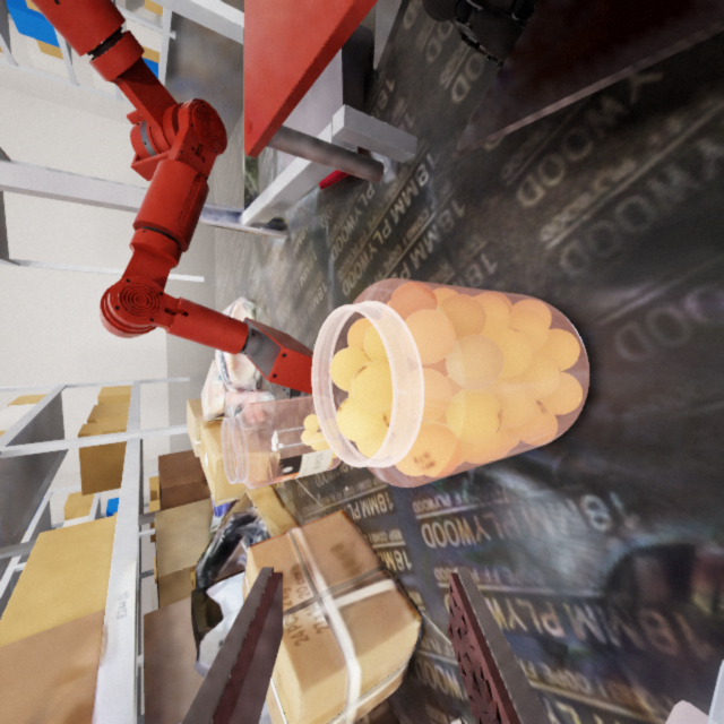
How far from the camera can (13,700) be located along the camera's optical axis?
520 millimetres

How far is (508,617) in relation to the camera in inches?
15.17

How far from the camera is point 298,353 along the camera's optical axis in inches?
14.88

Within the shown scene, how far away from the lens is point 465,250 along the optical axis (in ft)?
1.368

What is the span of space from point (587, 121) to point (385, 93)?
0.363 metres

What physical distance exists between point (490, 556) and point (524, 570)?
0.142 feet

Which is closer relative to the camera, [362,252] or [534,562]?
[534,562]

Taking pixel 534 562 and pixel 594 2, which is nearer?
pixel 594 2

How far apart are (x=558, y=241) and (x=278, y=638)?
1.219ft

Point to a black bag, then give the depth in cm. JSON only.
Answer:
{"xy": [226, 553], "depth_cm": 90.8}

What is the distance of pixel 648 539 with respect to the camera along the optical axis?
0.274 meters

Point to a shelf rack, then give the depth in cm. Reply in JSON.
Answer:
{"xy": [115, 707], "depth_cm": 50.8}

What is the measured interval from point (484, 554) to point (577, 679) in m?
0.126

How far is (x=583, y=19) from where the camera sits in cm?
19.1

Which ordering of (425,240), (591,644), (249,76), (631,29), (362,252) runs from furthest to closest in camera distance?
(362,252), (425,240), (591,644), (249,76), (631,29)

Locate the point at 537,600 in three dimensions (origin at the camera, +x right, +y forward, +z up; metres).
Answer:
(0.188, 0.355, -0.255)

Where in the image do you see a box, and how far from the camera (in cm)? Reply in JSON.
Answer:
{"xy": [62, 557], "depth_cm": 83.6}

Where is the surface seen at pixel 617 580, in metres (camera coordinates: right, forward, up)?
(0.226, 0.294, -0.194)

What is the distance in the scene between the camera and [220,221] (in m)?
0.812

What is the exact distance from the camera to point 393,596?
52.5 centimetres
